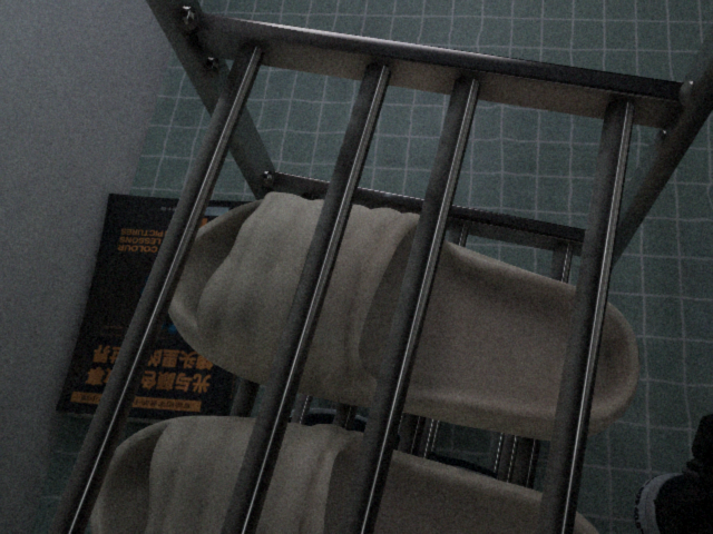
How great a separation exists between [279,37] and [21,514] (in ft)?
2.071

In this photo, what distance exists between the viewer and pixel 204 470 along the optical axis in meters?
0.320

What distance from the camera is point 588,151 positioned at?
833mm

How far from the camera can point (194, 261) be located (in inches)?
16.03

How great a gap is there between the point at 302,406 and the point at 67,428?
14.76 inches

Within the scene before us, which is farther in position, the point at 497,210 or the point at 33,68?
the point at 497,210

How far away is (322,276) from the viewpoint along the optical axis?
260 millimetres

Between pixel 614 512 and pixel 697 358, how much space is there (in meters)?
0.185

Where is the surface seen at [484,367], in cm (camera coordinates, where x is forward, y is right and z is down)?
(36.7, 6.7, 5.3)

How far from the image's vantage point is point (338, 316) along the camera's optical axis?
0.324 metres

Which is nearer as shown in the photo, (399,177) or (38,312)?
(38,312)

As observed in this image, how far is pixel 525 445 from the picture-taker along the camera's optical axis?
367mm

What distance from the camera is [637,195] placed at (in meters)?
0.327

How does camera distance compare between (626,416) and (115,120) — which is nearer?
(626,416)

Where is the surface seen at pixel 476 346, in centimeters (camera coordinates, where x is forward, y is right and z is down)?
(37.2, 6.4, 4.3)

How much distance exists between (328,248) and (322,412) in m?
0.404

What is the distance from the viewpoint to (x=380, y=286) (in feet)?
1.283

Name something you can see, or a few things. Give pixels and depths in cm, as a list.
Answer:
- metal shoe rack (338, 53): 29.4 cm
